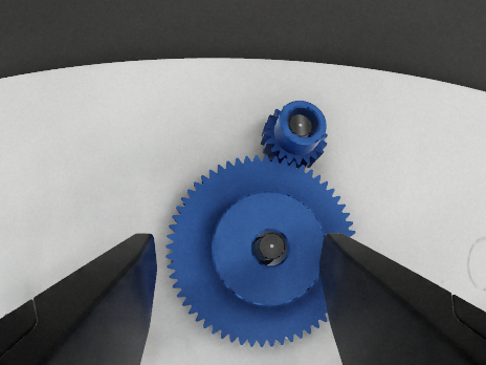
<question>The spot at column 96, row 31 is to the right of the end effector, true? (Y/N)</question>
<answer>N</answer>
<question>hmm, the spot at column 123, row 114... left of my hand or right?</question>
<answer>left</answer>
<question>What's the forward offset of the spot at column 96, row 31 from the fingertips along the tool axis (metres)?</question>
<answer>0.09 m</answer>
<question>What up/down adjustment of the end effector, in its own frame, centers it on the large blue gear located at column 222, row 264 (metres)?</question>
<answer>down: 0.01 m</answer>
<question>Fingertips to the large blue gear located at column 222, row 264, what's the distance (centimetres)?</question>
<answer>2 cm</answer>
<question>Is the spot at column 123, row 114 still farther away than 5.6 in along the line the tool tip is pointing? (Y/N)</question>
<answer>N</answer>
